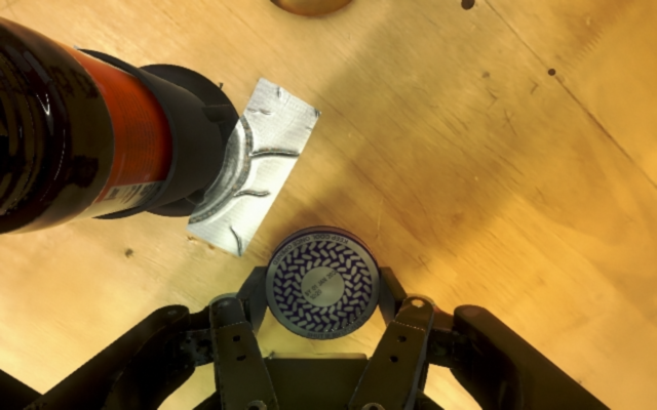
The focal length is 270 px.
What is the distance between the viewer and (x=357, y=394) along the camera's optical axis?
0.062 meters

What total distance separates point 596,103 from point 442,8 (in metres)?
0.133

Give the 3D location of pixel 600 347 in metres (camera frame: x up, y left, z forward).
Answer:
(-0.123, -0.234, 0.231)

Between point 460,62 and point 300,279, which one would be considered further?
point 460,62

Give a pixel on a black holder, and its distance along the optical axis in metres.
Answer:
(205, 132), 0.159 metres

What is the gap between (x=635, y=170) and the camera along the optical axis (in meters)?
0.206

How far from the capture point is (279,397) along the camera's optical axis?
0.229 ft

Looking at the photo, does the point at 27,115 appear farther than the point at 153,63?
No

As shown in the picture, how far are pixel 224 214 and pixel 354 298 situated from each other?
0.381 ft

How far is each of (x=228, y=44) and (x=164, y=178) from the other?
0.108 m

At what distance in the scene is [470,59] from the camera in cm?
18.9

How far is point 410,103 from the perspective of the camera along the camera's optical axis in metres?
0.192

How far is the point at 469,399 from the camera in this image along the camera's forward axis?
0.235m

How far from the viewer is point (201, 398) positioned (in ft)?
0.746

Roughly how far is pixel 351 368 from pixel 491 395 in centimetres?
4.7

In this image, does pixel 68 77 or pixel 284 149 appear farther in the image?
pixel 284 149

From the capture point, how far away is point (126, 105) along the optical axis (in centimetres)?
10.4

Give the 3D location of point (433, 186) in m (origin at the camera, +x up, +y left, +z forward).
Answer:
(0.014, -0.080, 0.203)
